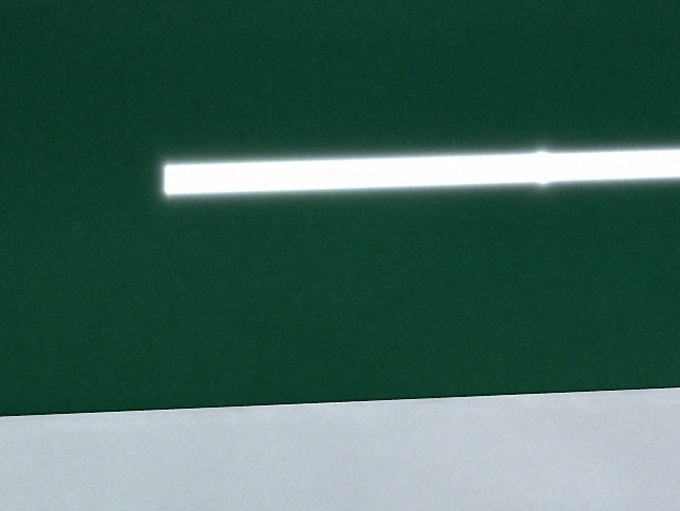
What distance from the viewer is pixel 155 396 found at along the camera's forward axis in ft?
0.611

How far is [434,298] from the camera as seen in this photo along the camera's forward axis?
7.71 inches

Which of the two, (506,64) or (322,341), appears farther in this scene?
(506,64)

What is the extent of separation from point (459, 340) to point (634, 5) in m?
0.077

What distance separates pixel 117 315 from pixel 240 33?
59mm

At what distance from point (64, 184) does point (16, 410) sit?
4.1 centimetres

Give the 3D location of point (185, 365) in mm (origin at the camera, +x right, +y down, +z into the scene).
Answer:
(-24, 17, 189)

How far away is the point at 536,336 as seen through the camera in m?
0.193

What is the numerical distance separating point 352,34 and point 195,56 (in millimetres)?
28

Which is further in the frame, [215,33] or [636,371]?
[215,33]

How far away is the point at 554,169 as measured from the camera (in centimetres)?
20.9

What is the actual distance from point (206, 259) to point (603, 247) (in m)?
0.065

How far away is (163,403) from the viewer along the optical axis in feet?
0.609

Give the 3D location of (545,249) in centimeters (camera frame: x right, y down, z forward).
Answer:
(3.4, -0.1, 20.1)

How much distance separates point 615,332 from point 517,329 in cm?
1.6

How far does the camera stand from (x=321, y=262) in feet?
0.651

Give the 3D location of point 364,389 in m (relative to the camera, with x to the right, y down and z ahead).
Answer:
(0.004, 0.021, 0.188)

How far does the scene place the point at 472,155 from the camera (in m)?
0.210

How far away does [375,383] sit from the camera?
0.618ft

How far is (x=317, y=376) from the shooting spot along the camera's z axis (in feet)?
0.619
